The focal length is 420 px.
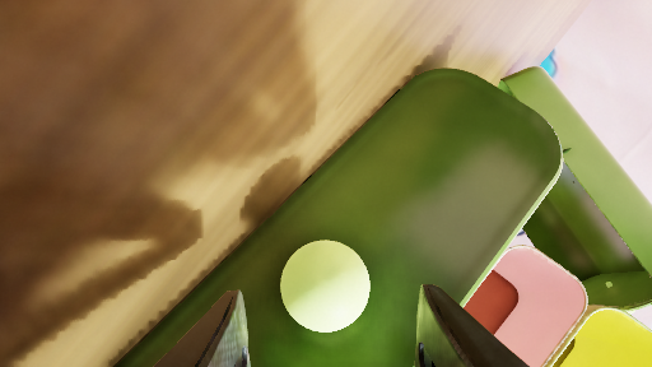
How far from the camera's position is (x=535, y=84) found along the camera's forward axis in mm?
342

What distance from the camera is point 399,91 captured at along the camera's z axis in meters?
0.159

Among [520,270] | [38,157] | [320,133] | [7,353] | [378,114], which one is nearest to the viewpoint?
[38,157]

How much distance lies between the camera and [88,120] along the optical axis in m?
0.061

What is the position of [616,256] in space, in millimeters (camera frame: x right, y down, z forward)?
(280, 70, 406)

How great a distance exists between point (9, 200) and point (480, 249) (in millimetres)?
119

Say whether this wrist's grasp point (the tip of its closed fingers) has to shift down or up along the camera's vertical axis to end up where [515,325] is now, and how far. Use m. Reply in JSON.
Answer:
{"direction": "down", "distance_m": 0.119}

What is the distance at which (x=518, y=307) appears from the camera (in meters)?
0.480

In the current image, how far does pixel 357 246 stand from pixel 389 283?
1.5cm

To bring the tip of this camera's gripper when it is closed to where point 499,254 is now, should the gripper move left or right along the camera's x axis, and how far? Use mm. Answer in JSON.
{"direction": "right", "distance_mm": 53}

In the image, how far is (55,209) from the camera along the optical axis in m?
0.066

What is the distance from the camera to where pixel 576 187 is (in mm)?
411

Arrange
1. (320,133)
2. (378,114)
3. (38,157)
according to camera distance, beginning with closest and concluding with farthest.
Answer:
(38,157) < (320,133) < (378,114)

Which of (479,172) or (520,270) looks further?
(520,270)

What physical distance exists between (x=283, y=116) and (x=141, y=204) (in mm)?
39

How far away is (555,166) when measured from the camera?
144 mm

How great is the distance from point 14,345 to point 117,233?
2.7 centimetres

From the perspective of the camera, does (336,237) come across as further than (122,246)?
Yes

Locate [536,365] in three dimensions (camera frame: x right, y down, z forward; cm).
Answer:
(15.8, 13.6, 31.7)

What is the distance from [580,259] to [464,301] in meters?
0.429

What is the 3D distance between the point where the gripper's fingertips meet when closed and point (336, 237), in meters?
0.039

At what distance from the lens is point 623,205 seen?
0.308 meters

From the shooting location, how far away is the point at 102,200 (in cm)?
7.3

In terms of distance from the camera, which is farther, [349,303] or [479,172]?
[479,172]

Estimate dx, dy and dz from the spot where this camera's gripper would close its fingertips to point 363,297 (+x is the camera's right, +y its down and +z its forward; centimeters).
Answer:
(0.9, 0.0, 1.3)

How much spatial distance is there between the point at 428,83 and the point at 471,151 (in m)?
0.032

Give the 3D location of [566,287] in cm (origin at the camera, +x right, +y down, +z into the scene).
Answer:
(19.7, 8.5, 34.6)
